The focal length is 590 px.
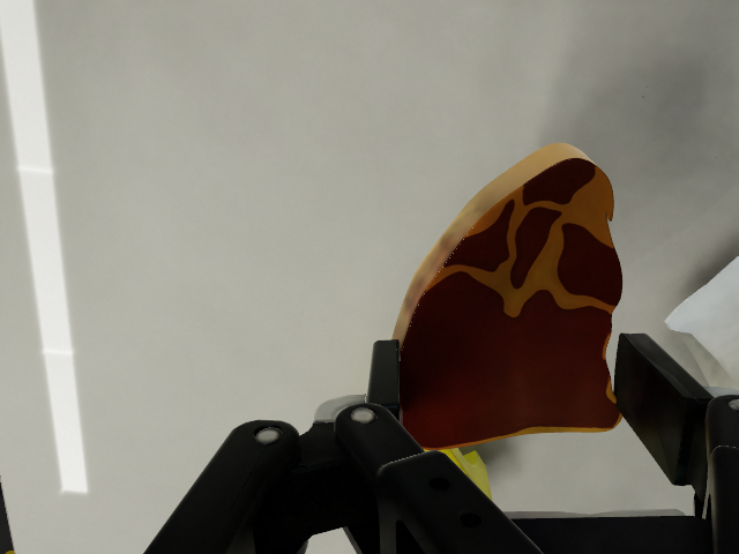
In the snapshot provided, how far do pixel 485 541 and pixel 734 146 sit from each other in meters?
0.196

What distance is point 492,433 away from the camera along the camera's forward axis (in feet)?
0.541

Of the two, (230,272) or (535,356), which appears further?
(230,272)

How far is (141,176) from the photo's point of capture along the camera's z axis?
0.723ft

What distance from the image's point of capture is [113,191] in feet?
0.732

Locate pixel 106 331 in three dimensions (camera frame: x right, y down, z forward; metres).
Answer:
(-0.112, 0.023, 0.251)

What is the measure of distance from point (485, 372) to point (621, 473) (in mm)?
170

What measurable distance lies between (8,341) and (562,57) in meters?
0.250

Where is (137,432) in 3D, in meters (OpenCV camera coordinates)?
(-0.108, 0.073, 0.275)

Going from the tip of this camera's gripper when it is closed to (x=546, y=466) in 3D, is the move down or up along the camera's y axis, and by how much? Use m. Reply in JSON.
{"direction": "down", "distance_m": 0.067}

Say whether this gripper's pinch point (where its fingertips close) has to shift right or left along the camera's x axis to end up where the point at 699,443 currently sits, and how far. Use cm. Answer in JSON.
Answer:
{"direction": "right", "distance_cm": 3.0}

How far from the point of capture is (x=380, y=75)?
0.203 meters

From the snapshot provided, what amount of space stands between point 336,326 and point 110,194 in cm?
10.2

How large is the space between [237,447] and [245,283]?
0.452ft

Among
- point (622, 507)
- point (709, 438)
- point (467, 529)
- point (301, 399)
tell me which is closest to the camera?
point (467, 529)

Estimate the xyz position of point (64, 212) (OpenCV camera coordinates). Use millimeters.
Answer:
(-118, -25, 227)

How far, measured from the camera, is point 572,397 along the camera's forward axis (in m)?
0.160

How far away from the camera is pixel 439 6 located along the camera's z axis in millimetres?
193

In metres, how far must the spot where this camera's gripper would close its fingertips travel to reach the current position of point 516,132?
0.089

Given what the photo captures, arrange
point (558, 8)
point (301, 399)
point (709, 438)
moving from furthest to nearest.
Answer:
point (301, 399), point (558, 8), point (709, 438)

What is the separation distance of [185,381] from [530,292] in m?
0.173

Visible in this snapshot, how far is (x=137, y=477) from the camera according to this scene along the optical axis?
287mm

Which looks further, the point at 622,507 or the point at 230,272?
the point at 622,507

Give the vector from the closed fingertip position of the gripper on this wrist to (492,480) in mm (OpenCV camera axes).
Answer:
(22, 75, 119)

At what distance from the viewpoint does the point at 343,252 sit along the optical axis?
23.3 cm

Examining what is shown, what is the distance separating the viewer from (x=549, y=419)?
163mm
